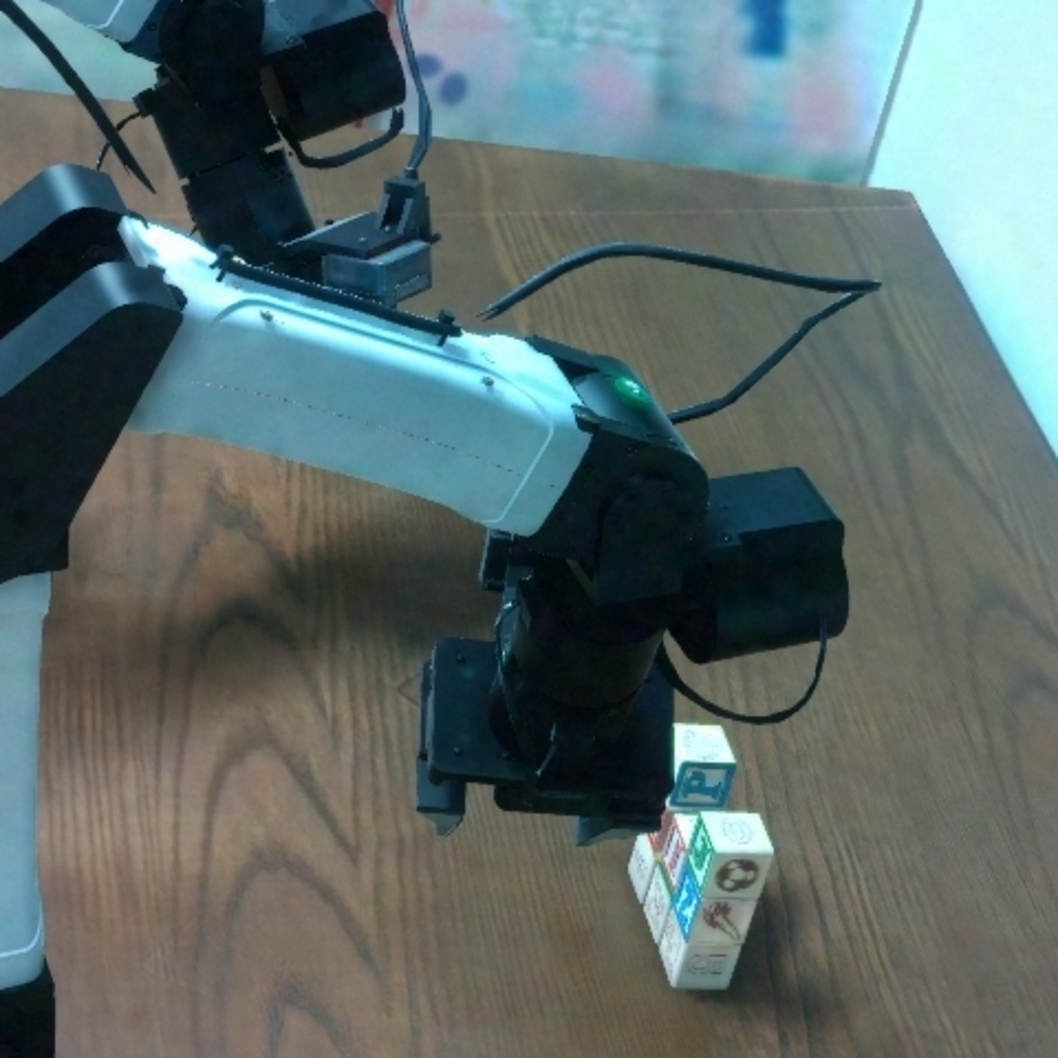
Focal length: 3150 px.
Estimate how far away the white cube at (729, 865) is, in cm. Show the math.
Real size ~ 4.0 cm
Edge pixels: (729, 813), (729, 897)
Size in the image = 897 - 813 = 84 px
Distance = focal length * real size / size in the image = 3150 * 4.0 / 84 = 150.0 cm
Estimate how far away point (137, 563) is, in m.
1.729
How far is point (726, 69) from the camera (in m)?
2.536
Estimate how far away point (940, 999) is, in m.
1.588
